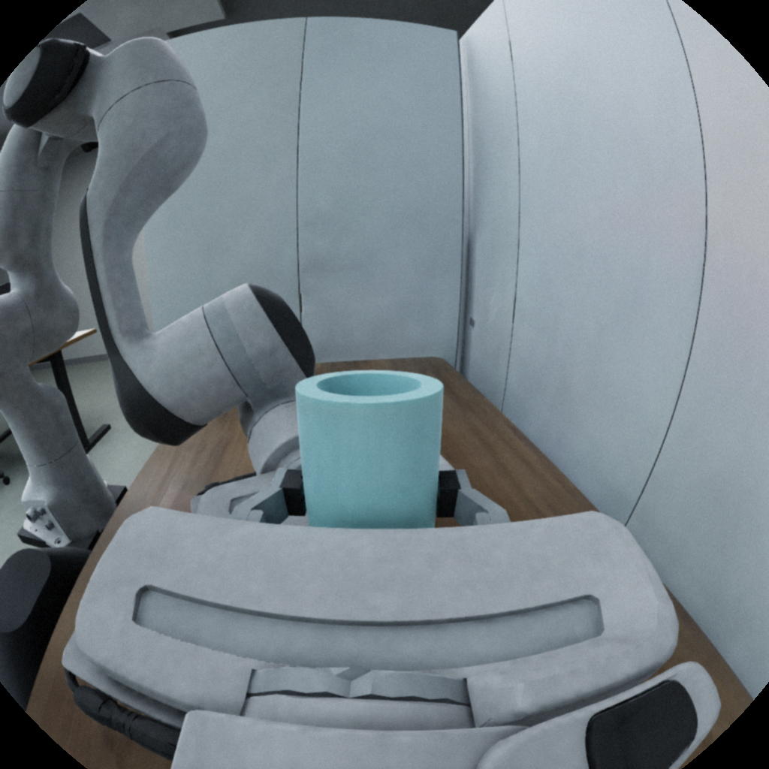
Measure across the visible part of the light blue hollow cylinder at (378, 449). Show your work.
Physical span ≈ 5.7 cm
Edge pixels: (299, 449), (439, 449)
Span in pixels = 439 − 299 = 140 px
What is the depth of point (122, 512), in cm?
30.2
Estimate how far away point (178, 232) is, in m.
0.639
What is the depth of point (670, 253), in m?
0.273
